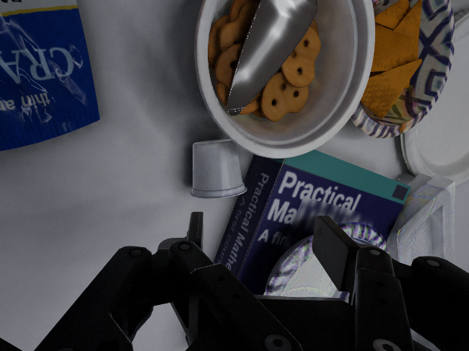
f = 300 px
From the image, the width of the small white cup is estimated at 0.04 metres.
From the camera's viewpoint, the farther of the golden-brown snack @ column 302, row 58 and the corn chip @ column 380, row 100 is the corn chip.
The depth of the silver spatula is 0.23 metres.
